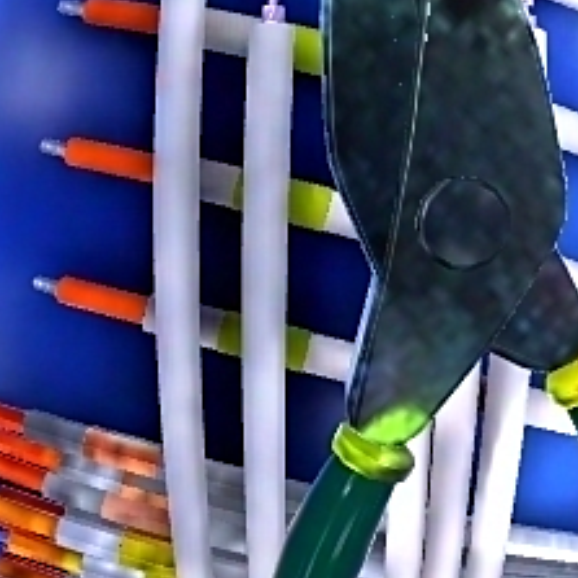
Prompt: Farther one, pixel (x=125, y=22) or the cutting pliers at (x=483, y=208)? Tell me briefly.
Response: The farther one is pixel (x=125, y=22).

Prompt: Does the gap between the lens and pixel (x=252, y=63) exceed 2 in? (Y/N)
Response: Y

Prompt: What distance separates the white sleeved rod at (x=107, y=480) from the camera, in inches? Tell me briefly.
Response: Around 5 in.

